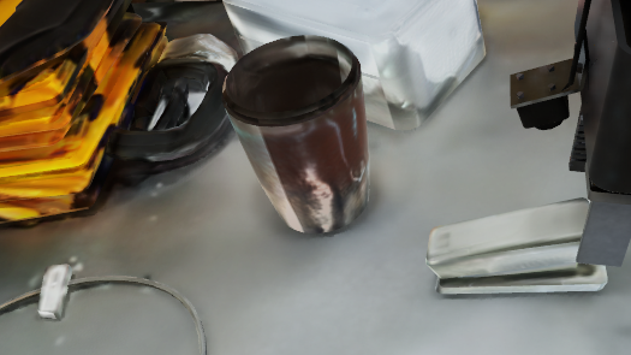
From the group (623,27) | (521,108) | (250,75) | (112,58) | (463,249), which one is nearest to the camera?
(623,27)

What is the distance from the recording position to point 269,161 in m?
0.595

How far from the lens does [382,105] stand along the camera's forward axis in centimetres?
69.8

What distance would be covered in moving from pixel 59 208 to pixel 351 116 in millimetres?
254

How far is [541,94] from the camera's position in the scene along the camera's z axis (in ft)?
1.510

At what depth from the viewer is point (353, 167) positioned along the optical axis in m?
0.612

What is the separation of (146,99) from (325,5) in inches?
7.00

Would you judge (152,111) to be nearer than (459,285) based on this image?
No

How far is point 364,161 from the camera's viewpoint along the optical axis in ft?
2.042

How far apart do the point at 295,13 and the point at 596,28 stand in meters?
0.305

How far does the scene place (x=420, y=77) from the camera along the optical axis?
0.689 metres

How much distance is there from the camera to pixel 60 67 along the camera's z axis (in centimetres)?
67.8

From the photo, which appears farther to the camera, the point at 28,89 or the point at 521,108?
the point at 28,89

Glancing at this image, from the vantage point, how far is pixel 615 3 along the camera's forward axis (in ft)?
1.303

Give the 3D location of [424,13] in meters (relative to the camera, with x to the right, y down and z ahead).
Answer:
(0.078, -0.117, 0.670)

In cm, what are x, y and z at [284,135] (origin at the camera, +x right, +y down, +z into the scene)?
(-1.9, -2.6, 57.2)

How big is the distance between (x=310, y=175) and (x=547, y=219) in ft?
0.495
